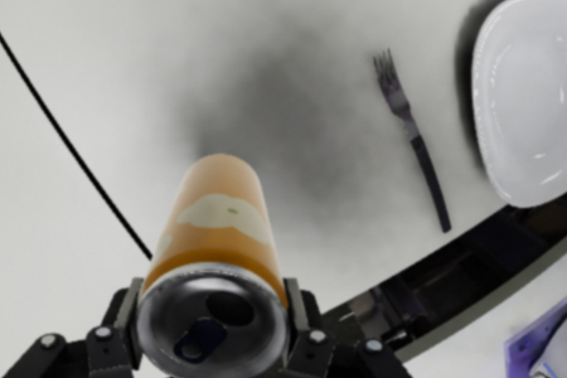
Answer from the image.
How far apart sideways are the gripper tips and the fork at 396,105, and in what direction in metres?
Answer:
Right: 0.152 m.
In 3D, how far are the fingertips from the white plate at 553,67 in metres?
Answer:
About 0.413 m.
remaining gripper advance to the fork at 396,105 in metres?
Answer:
About 0.174 m.
What vertical offset, in the gripper frame, lies between the fork at 396,105 and the gripper's approach axis in metres?
Answer:
Up: 0.072 m.
